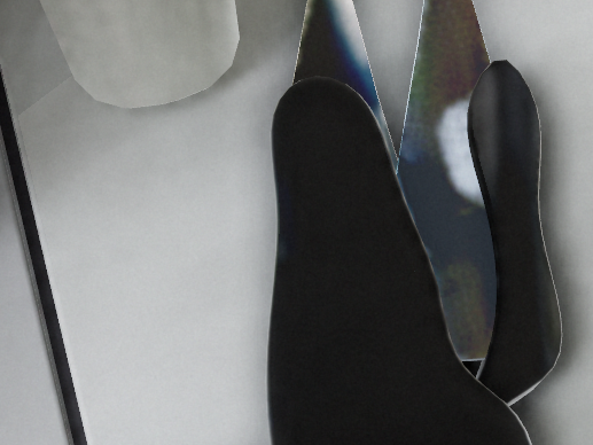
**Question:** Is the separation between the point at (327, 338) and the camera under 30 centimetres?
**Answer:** yes

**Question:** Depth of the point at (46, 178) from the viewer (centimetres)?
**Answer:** approximately 15.9 centimetres

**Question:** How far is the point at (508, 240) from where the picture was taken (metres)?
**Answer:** approximately 0.145 metres

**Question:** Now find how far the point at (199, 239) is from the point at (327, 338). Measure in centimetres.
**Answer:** approximately 2.4 centimetres

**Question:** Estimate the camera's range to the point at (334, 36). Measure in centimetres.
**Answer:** approximately 15.7 centimetres

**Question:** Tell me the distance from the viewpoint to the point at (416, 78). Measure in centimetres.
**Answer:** approximately 15.4 centimetres

